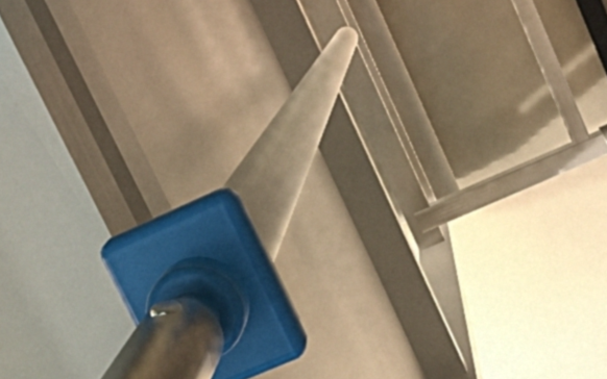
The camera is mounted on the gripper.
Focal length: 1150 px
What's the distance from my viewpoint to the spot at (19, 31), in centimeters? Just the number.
33.4

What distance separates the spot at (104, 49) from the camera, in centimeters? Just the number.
64.9

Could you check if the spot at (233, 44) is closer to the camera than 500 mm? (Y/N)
N

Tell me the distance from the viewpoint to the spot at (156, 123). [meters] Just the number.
0.689

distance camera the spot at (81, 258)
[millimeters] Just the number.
336

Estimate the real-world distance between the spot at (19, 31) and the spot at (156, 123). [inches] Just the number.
14.0

